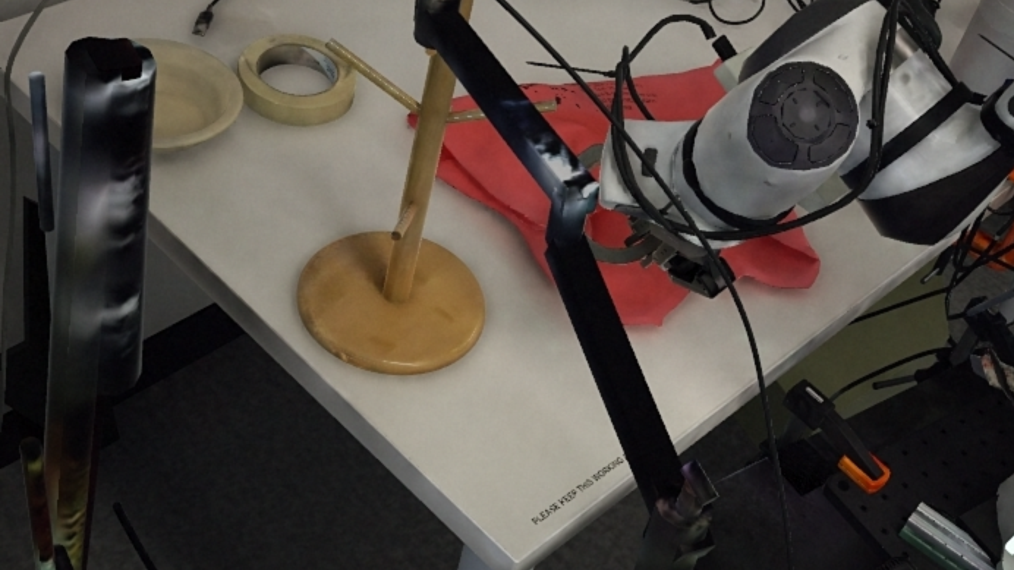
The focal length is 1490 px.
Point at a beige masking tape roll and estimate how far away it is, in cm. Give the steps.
Location: (287, 46)
Edges: (237, 72), (355, 89)
Size in the image = √((355 − 237)² + (89 − 72)²) = 119 px
Physical size ≈ 11.5 cm
Depth = focal length × physical size ÷ size in the image = 1490 × 11.5 ÷ 119 = 144.0 cm
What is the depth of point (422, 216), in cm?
122.2
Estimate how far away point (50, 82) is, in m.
1.411
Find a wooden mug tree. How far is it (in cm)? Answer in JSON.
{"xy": [412, 321], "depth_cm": 127.9}
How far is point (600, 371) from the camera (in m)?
0.783
